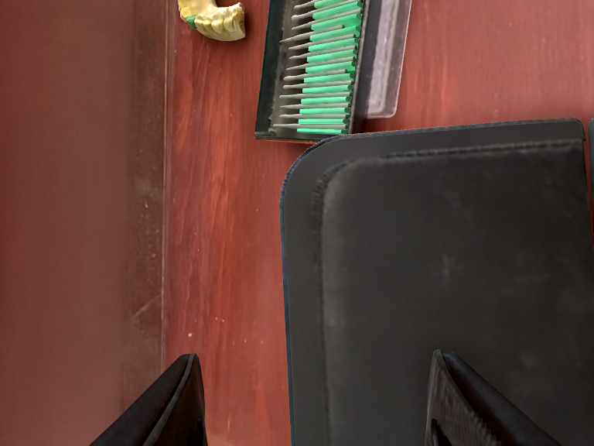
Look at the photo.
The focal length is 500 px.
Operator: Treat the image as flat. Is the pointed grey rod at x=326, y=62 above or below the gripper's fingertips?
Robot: Above.
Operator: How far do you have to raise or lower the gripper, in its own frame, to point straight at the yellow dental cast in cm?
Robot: 3.8 cm up.
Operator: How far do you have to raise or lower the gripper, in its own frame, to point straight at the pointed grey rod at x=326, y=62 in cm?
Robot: 3.2 cm up.
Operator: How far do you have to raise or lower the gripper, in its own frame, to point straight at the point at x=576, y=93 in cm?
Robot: 3.4 cm up.
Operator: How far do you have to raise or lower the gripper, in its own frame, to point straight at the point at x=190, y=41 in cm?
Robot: 2.2 cm up.
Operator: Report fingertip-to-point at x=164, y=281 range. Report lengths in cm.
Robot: 25.5 cm.
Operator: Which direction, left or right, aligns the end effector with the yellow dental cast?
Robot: Left.
